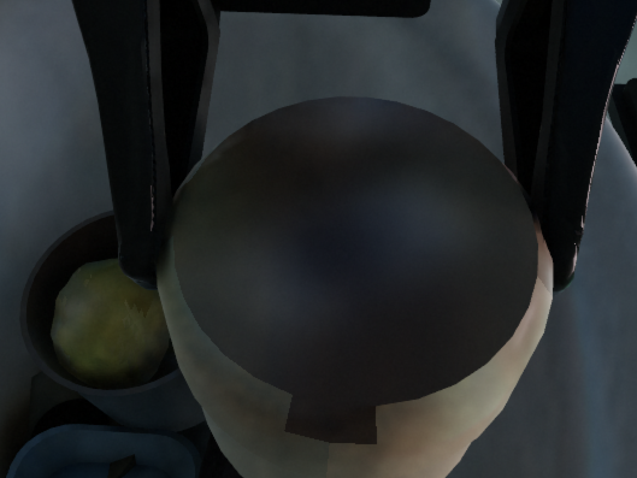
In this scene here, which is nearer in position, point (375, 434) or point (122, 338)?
point (375, 434)

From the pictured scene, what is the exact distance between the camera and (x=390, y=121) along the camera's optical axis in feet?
0.377

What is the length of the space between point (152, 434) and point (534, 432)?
0.182 meters

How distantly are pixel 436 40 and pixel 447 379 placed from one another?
0.265 m

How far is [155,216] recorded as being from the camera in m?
0.104

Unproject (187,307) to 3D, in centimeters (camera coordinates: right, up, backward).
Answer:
(-1.8, -1.0, -9.6)

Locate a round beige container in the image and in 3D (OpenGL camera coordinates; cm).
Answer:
(337, 316), at (0.3, -1.1, -9.2)

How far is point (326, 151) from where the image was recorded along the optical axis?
4.39 inches

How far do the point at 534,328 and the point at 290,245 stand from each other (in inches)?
1.45

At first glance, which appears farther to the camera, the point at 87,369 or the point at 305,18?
the point at 305,18

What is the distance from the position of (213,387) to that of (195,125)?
0.056m

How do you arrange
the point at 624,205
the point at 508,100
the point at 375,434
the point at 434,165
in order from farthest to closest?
the point at 624,205, the point at 508,100, the point at 434,165, the point at 375,434

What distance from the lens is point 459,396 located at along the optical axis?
8.6cm

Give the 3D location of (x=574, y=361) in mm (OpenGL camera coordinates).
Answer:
(85, -41, -218)

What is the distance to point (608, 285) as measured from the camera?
22.9 centimetres

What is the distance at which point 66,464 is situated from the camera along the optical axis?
1.042ft

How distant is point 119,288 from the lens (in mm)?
282

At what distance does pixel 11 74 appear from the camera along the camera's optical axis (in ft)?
1.158
